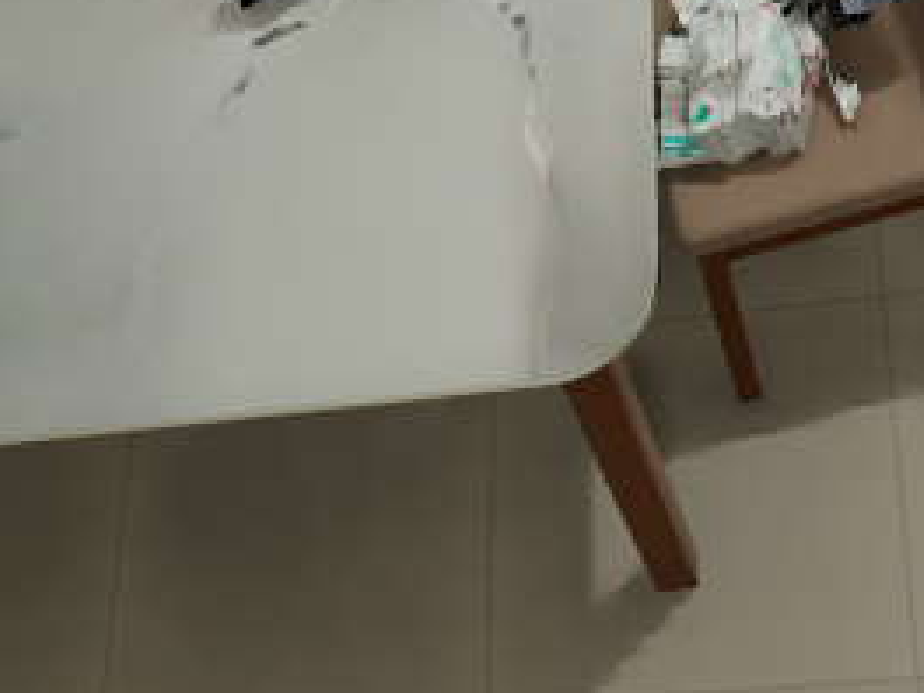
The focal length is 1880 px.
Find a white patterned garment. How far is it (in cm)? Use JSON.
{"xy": [733, 47], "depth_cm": 235.4}
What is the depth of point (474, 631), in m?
2.732
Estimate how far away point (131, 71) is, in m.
2.301
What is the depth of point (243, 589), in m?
2.856
